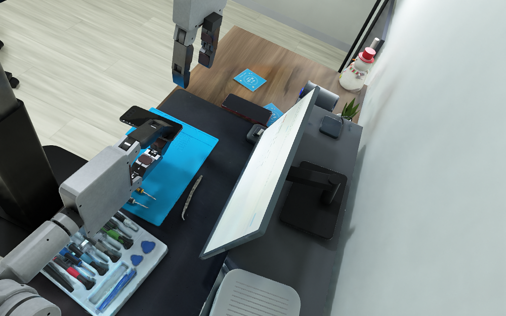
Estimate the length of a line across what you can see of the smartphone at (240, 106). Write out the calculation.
Real size ≈ 16.2 cm
Opposite edges: (224, 99), (269, 119)
Apparent size = sqrt((269 - 224)^2 + (119 - 99)^2) = 49 px
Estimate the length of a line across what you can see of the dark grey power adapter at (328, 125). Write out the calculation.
Real size ≈ 5.5 cm
Opposite edges: (321, 122), (340, 131)
Apparent size = sqrt((340 - 321)^2 + (131 - 122)^2) = 21 px
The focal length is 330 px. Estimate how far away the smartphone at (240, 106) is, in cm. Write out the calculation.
Depth = focal length * real size / apparent size = 330 * 16.2 / 49 = 109.1 cm
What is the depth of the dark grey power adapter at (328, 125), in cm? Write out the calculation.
Depth = focal length * real size / apparent size = 330 * 5.5 / 21 = 86.4 cm
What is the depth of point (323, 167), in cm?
77.5
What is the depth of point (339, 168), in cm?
80.7
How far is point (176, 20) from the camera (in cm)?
66.3
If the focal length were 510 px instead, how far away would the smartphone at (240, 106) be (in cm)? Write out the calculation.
Depth = focal length * real size / apparent size = 510 * 16.2 / 49 = 168.6 cm
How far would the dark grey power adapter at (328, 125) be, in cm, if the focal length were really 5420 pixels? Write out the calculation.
Depth = focal length * real size / apparent size = 5420 * 5.5 / 21 = 1419.5 cm
